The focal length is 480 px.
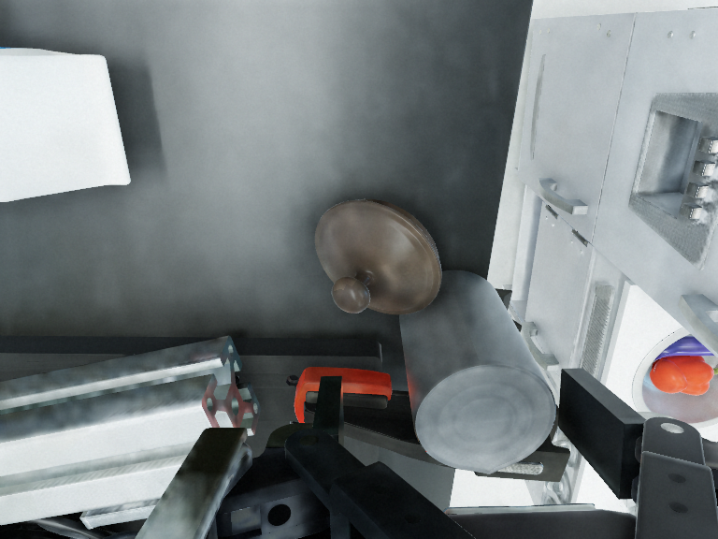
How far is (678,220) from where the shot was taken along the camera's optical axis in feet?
1.41

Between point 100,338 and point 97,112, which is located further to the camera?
point 100,338

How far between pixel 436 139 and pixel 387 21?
41 mm

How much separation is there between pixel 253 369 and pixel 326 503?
0.357 ft

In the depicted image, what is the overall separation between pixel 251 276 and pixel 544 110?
2.184 feet

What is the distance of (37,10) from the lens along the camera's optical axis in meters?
0.15

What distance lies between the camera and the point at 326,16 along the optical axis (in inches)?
6.04

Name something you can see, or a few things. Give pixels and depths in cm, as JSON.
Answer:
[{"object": "cabinet door", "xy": [563, 273], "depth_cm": 68.4}, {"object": "red bell pepper", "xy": [694, 370], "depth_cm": 57.4}, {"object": "grey cylinder", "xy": [481, 393], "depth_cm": 14.3}, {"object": "brown round lid", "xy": [373, 232], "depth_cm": 15.8}]

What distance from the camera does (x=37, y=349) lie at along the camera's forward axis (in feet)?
0.65

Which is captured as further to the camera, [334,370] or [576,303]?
[576,303]

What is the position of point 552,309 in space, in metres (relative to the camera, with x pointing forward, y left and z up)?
(0.728, -0.291, -0.060)

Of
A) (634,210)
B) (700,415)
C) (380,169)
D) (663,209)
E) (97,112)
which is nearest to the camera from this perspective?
(97,112)

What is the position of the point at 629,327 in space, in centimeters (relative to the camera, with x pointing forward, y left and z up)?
(52.8, -29.6, -6.3)

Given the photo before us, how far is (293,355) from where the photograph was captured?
19.7 centimetres

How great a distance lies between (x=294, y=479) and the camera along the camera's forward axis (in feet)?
0.36

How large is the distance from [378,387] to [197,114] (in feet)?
0.40

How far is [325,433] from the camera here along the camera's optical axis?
0.12 metres

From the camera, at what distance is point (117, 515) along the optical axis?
0.18m
